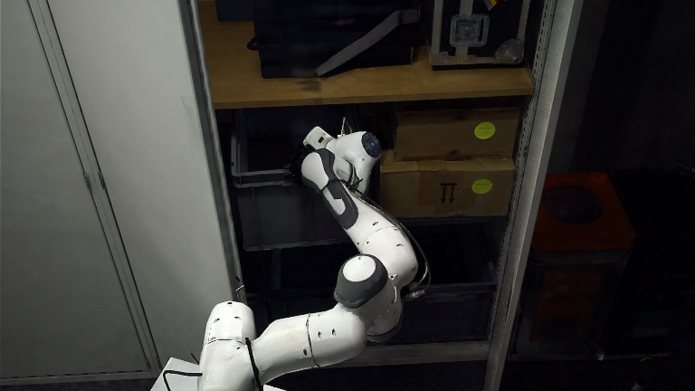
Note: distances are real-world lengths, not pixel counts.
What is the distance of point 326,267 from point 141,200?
1.27 meters

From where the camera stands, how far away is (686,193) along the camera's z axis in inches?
101.25

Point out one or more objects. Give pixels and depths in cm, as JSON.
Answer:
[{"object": "cabinet", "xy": [563, 21], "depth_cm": 140.8}, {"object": "carton", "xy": [461, 195], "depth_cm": 235.9}]

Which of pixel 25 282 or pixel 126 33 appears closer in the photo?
pixel 126 33

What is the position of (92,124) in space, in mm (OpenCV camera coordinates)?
(-678, -189, 1989)

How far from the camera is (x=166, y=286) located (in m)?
2.21

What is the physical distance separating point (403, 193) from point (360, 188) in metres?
0.52

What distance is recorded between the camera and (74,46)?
1797 mm

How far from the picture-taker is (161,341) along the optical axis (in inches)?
102.48

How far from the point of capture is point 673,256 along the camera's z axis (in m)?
2.48

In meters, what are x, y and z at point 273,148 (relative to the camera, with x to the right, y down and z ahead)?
(-0.265, -0.168, 2.688)

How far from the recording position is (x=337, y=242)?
2.32 metres

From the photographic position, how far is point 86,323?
102.62 inches

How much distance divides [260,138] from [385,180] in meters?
0.63

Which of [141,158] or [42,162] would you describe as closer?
[141,158]

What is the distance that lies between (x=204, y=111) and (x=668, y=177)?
1835 millimetres

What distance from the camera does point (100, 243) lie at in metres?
2.35

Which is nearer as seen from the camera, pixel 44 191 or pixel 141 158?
pixel 141 158
